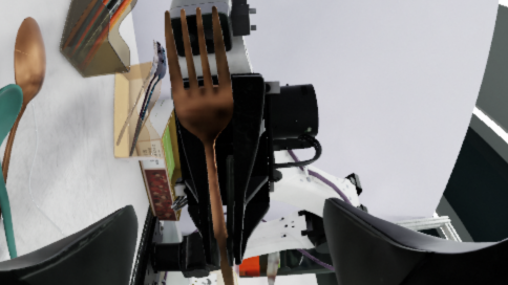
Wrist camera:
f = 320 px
<question>whats the distance gripper tips -> the amber utensil tray located at (129,144)
(in cm)</question>
<answer>~39.3 cm</answer>
<question>How much left-right adjustment before the fingers are lined up with the copper spoon located at (23,51) (cm)?</question>
<answer>left: 12.2 cm</answer>
<question>Determine if the end effector, advanced 10 cm along its pointing direction, would still be short of the copper spoon located at (23,51). Write 1 for yes and 0 for no.</question>
<answer>0</answer>
